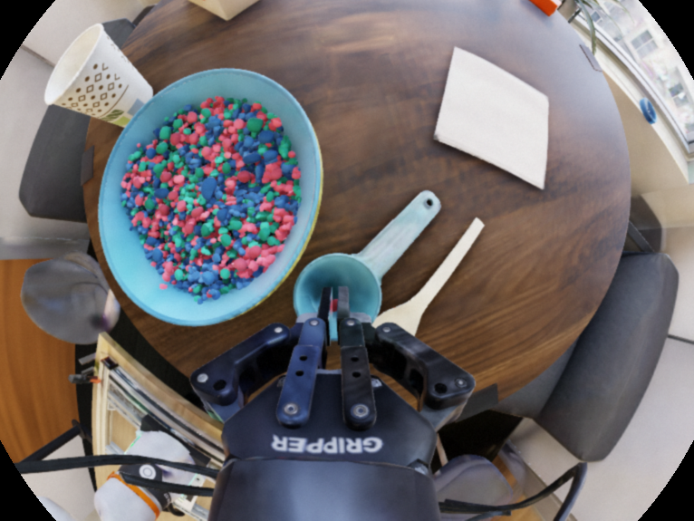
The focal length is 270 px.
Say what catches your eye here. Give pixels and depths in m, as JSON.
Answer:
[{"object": "bowl", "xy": [125, 255], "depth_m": 0.156}, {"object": "white napkin", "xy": [512, 122], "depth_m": 0.208}]

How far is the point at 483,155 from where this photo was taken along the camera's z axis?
0.21 meters

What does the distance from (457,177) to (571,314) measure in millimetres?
197

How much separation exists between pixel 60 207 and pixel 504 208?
1.45m

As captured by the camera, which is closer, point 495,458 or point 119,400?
point 119,400

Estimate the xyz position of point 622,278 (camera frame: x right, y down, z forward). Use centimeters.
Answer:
(119.7, 7.9, 72.6)

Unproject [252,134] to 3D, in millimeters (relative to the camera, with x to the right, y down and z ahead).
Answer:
(-65, -87, 164)

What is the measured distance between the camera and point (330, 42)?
0.21 metres

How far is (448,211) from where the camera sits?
0.21 meters

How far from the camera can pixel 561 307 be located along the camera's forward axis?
0.22m

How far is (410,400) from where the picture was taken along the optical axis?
219 mm

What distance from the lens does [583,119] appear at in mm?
211

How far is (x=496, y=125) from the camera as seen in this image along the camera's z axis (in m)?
0.21

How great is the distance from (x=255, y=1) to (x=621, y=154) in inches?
20.49

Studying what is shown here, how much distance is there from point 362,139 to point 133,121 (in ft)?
0.62

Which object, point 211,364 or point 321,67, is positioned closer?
point 211,364

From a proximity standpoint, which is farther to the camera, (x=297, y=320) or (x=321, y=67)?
(x=321, y=67)

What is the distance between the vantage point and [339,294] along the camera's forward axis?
0.551 ft
